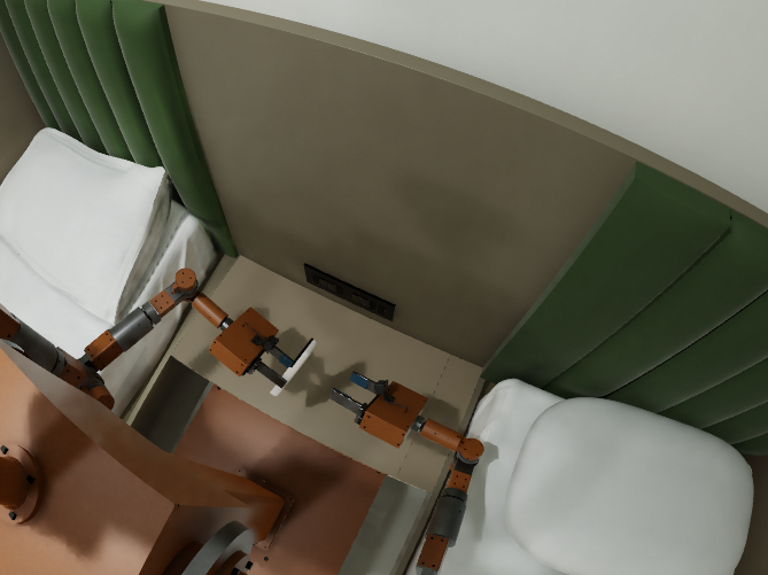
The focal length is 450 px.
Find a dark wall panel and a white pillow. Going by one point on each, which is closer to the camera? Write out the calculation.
Dark wall panel: at (385, 309), depth ≈ 115.1 cm
White pillow: at (61, 208), depth ≈ 97.9 cm
Comparison: 97.9 < 115.1
Answer: white pillow
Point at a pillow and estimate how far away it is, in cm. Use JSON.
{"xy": [658, 514], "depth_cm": 73.1}
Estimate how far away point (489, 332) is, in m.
1.04
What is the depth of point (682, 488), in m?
0.77
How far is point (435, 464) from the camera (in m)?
1.04
